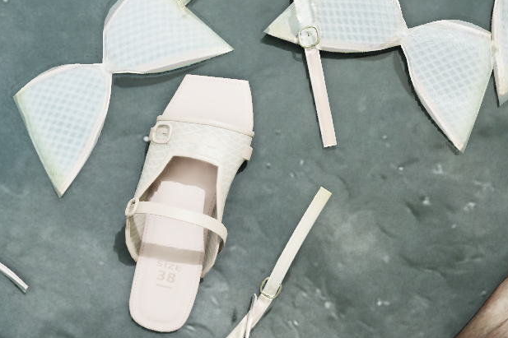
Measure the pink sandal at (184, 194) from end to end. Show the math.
True span ≈ 24.9 cm
Opposite edges: (145, 327), (219, 77)
Apparent span = √((219 - 145)² + (327 - 77)²) = 261 px
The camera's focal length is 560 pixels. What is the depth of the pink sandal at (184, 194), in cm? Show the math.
Distance = focal length · true span / apparent span = 560 · 24.9 / 261 = 53.4 cm
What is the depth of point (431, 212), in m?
0.54
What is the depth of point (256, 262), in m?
0.54
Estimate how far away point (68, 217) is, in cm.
54.1
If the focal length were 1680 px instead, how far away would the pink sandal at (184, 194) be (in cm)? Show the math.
Distance = focal length · true span / apparent span = 1680 · 24.9 / 261 = 160.3 cm
